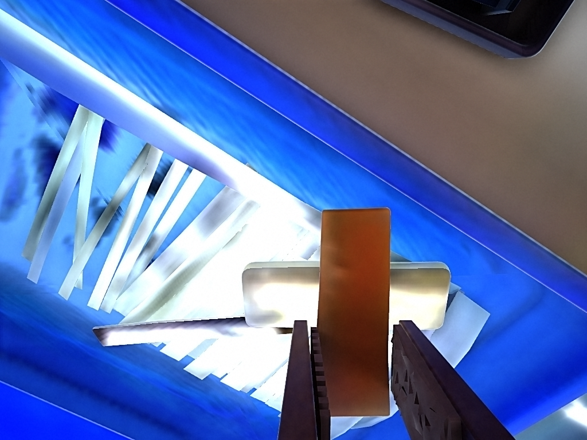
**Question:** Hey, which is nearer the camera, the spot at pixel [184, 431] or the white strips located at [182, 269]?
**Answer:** The white strips located at [182, 269]

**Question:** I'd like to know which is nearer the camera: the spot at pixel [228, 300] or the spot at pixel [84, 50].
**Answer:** The spot at pixel [84, 50]

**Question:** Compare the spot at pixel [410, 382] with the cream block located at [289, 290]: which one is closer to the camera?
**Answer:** The spot at pixel [410, 382]

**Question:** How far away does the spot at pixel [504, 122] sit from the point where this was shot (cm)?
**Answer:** 13.7 cm

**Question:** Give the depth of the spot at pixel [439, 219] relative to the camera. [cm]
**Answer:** 15.3 cm

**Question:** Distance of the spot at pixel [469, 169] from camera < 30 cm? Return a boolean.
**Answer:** True

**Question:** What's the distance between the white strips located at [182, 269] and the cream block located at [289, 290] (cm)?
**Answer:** 4.6 cm

